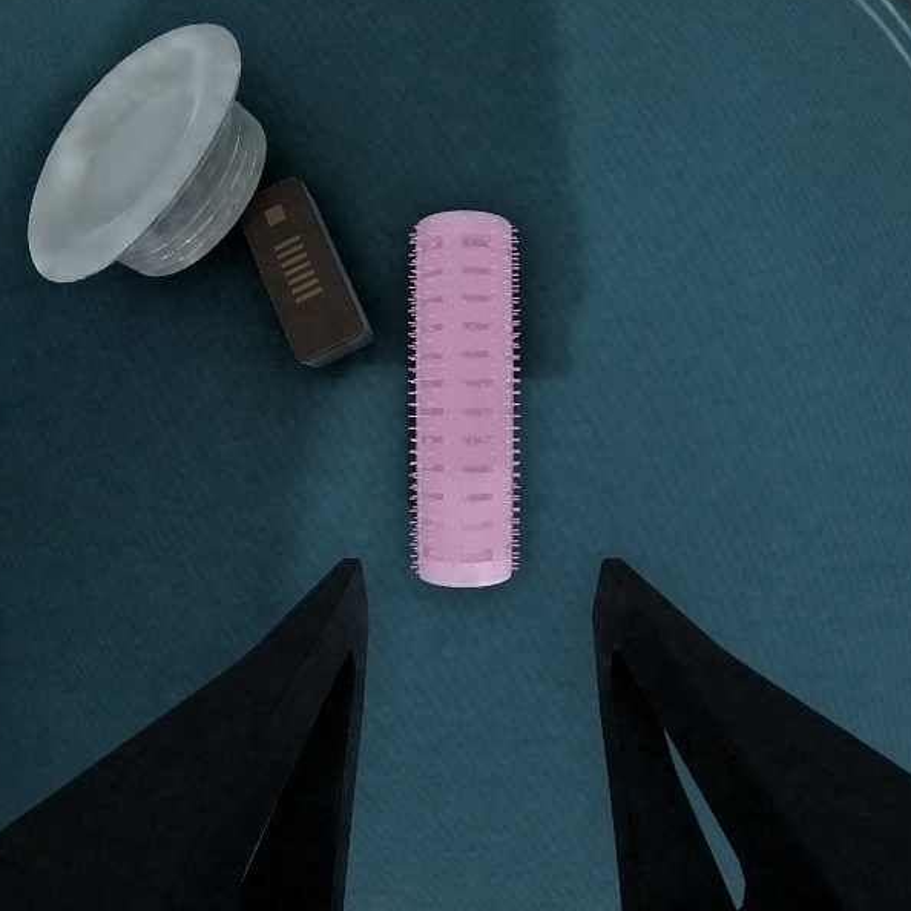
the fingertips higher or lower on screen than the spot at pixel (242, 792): higher
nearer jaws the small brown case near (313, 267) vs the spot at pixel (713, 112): small brown case near (313, 267)
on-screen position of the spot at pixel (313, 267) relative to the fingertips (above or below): above
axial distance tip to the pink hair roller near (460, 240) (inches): 1.9
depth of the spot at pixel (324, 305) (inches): 4.6
